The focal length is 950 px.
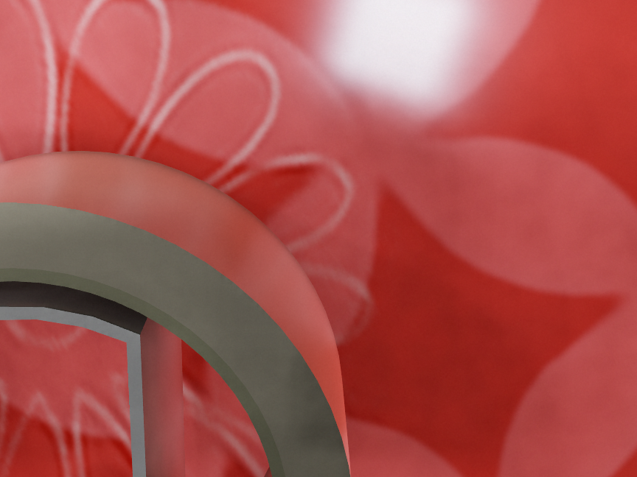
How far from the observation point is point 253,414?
0.14m

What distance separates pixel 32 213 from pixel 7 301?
1.4 centimetres

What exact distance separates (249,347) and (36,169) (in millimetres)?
51

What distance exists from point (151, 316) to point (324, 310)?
52mm

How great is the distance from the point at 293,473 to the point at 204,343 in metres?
0.03

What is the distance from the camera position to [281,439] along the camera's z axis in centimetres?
14.3

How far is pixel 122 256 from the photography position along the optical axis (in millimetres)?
135

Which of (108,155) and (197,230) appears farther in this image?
(108,155)

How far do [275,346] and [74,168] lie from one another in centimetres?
5.0

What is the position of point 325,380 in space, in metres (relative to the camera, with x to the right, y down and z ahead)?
(0.001, 0.022, 0.148)

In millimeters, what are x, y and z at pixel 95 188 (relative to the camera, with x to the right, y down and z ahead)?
(-35, -8, 147)

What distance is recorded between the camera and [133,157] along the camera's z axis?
0.579ft

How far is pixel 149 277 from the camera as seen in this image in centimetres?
13.6

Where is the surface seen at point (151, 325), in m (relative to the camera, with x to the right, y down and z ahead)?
(-0.026, 0.014, 0.146)

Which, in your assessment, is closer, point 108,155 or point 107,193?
point 107,193

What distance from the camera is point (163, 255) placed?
0.14 m

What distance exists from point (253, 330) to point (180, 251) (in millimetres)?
16

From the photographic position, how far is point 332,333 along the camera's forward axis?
0.602ft

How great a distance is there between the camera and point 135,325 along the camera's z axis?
138mm

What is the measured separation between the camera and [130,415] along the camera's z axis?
0.457 ft
